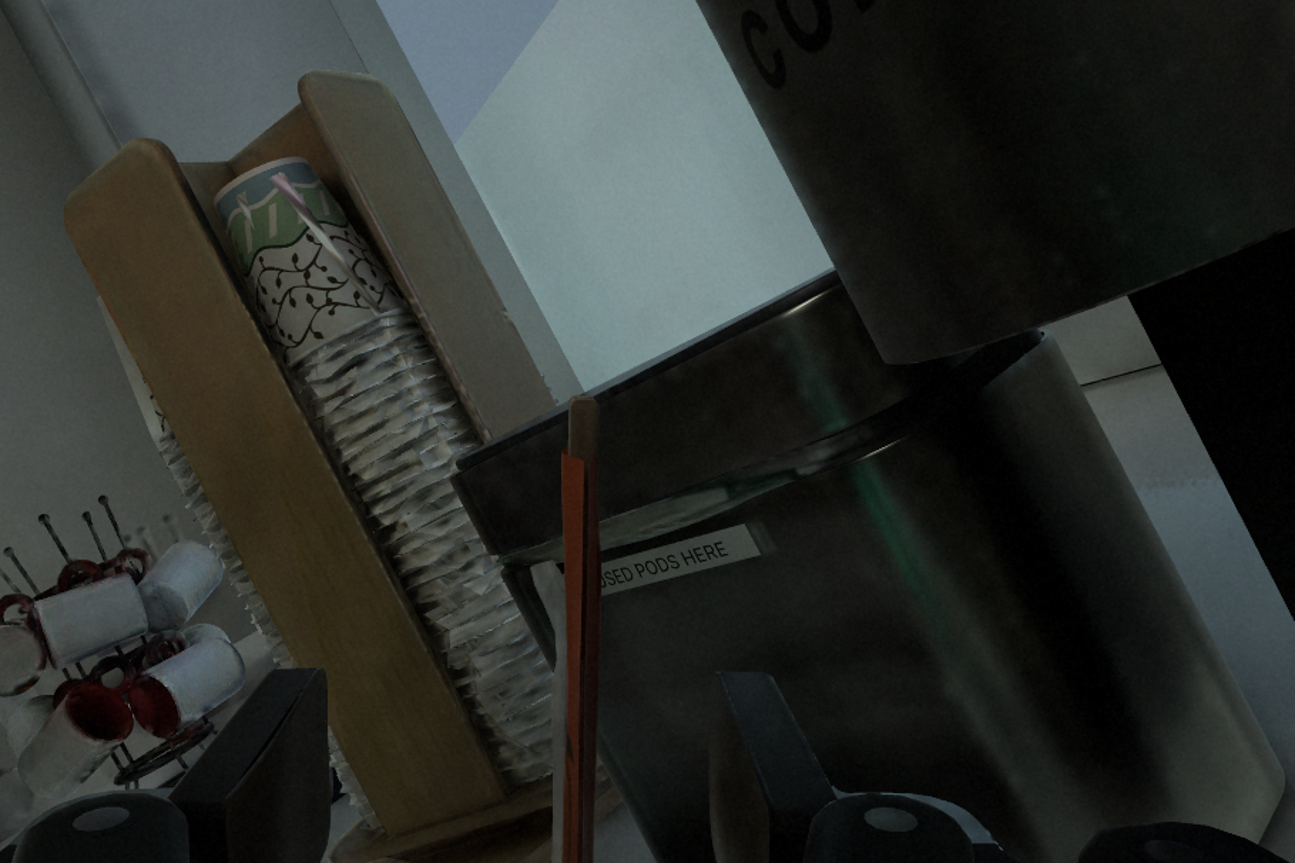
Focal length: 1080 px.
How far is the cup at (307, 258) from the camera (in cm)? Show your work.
Real span ≈ 11.1 cm
Edge pixels: (260, 165), (346, 335)
Span in pixels = √((346 − 260)² + (335 − 165)²) = 191 px
Depth = focal length × real span ÷ span in pixels = 1080 × 11.1 ÷ 191 = 62.8 cm
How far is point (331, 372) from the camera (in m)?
0.606
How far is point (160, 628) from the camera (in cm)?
146.5
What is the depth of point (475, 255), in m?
0.704
